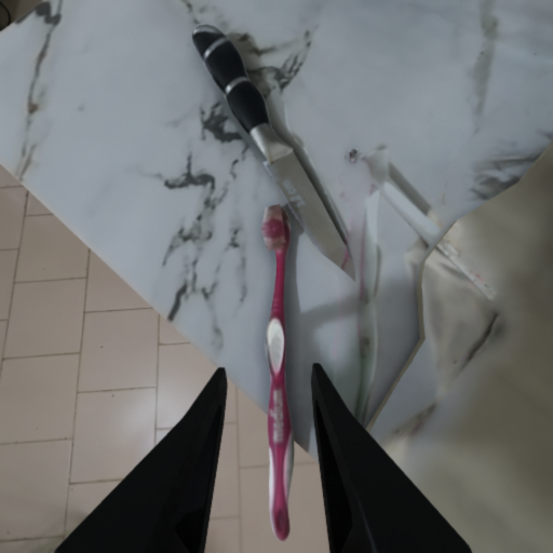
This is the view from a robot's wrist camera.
the kitchen knife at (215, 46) distance along gripper axis:
16.6 cm
range to the point at (450, 237) from gripper tips:
14.4 cm
remaining gripper advance to the point at (495, 231):
7.8 cm
fingertip-to-point at (483, 287) distance:
14.2 cm
